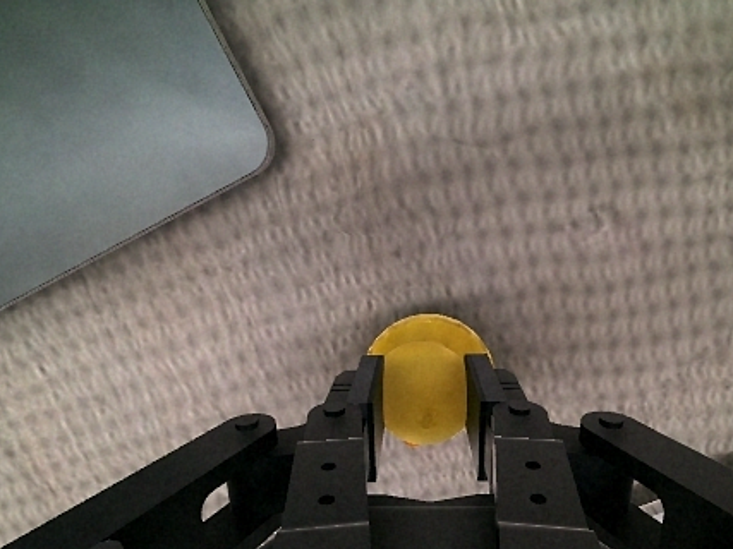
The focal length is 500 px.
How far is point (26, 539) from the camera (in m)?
0.075
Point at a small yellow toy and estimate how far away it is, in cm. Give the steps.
Location: (421, 398)
Opposite edges: (424, 341), (424, 444)
Span in pixels = 444 - 341 = 103 px
Real span: about 3.1 cm
Depth = focal length * real span / span in pixels = 500 * 3.1 / 103 = 15.0 cm
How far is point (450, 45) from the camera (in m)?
0.163
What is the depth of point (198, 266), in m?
0.186
